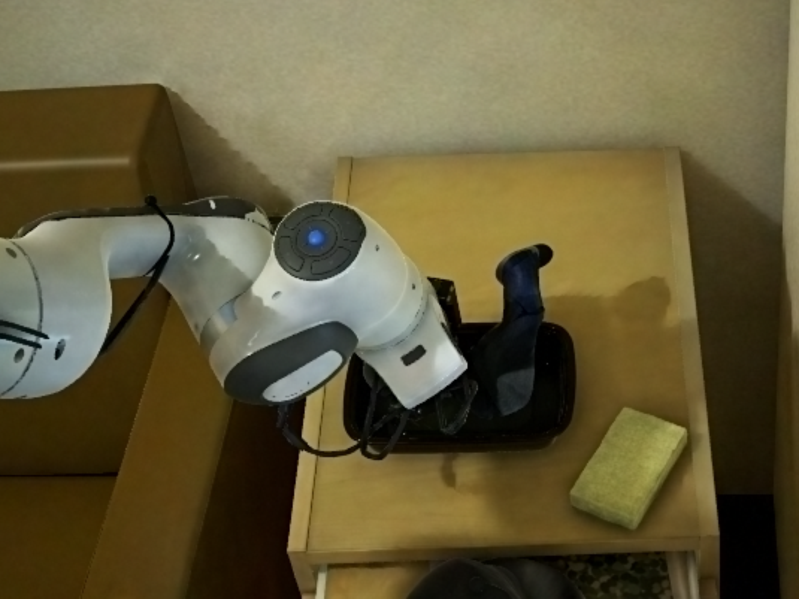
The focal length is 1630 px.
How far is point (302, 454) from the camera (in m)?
1.585
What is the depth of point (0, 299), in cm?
106.5
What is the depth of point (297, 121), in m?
1.871
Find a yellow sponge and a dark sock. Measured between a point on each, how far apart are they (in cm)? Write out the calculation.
Yellow sponge: pixel (630, 448), depth: about 151.6 cm
Dark sock: pixel (493, 374), depth: about 152.8 cm
Gap in the image plane: about 14.4 cm
Depth gap = 152.8 - 151.6 = 1.2 cm
Distance = sqrt(gap in the image plane^2 + depth gap^2) = sqrt(14.4^2 + 1.2^2) = 14.4 cm
